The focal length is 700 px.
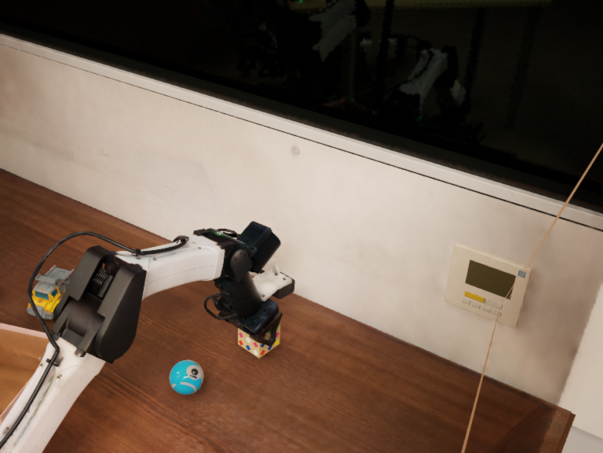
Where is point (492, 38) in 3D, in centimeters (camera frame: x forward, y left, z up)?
(106.0, -28.9, 28.3)

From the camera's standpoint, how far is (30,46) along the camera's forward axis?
61.84 inches

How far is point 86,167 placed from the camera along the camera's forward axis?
166.1cm

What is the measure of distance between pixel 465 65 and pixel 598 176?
0.870 feet

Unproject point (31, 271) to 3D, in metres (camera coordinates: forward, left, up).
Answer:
(1.496, 0.576, -0.096)

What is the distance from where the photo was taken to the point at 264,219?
4.652 feet

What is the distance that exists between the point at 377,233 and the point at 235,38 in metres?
0.452

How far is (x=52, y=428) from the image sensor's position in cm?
88.3

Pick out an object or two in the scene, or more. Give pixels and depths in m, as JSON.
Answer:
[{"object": "blue ball", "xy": [191, 380], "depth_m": 1.190}]

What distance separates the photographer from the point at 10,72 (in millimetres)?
1656

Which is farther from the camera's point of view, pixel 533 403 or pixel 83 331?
pixel 533 403

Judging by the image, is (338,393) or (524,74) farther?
(338,393)

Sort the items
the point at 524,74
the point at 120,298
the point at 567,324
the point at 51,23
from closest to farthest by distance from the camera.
the point at 120,298 → the point at 524,74 → the point at 567,324 → the point at 51,23

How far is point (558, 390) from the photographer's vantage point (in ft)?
3.992

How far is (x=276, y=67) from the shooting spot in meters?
1.298

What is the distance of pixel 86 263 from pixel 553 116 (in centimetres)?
71.1

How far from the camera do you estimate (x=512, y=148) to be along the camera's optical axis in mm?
1122

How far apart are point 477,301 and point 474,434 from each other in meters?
0.221
